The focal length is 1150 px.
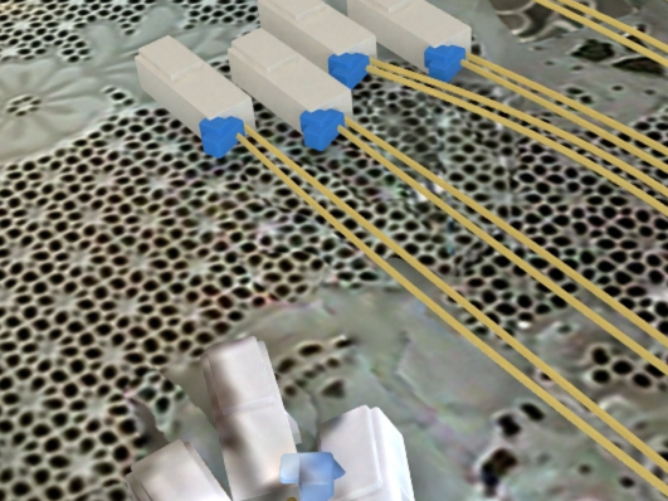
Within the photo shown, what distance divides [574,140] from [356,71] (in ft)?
0.16

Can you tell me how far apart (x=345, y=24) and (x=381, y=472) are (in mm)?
119

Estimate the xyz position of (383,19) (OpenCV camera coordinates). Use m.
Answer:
(0.011, -0.050, 0.248)

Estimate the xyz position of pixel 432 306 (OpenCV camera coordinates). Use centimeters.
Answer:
(1.6, 0.9, 18.4)

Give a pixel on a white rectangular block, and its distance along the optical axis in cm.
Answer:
(266, 448), 16.3 cm

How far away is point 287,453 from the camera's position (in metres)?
0.16

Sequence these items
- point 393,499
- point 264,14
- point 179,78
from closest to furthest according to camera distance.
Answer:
1. point 393,499
2. point 179,78
3. point 264,14

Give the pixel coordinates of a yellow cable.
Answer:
(644, 52)

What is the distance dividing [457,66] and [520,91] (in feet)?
0.06

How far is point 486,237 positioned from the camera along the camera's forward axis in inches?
7.66

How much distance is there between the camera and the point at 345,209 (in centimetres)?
20.4

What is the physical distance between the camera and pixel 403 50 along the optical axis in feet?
0.81

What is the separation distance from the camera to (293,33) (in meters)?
0.25

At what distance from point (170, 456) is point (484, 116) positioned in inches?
3.84

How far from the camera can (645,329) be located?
6.98 inches

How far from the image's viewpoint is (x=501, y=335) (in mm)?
179

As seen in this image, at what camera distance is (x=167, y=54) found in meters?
0.24

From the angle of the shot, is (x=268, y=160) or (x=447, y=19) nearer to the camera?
(x=268, y=160)

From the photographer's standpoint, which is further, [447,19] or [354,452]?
[447,19]
